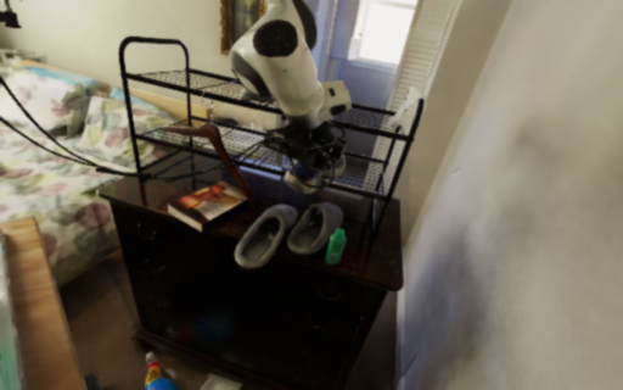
1. How much distance separates the camera from the wooden clothes hanger at (206,128)? (Unit: m)
0.773 meters
2. What's the camera's distance to the black metal shoe rack at (123,74)? (Unit: m)
0.740 meters
3. When you look at this photo, can you tell me which of the two, the spot at (478,35) or the book at (194,210), is positioned farther away from the camera that took it?
the spot at (478,35)
4. Determine the distance from the wooden clothes hanger at (206,128) to the black metal shoe rack at (123,74). (Unit: m)
0.258 meters
